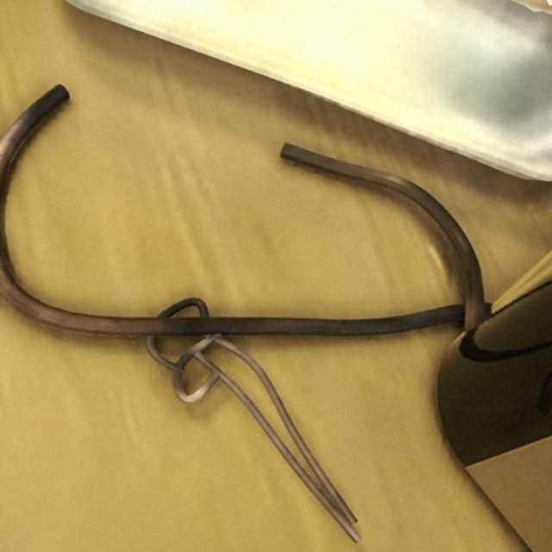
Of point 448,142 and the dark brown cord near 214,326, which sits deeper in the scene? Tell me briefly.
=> Point 448,142, by depth.
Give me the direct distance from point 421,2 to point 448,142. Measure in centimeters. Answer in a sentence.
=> I get 5.1 centimeters.
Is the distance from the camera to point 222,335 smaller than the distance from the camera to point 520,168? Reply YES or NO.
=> YES
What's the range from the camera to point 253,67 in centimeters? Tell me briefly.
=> 23.6 centimeters or so.
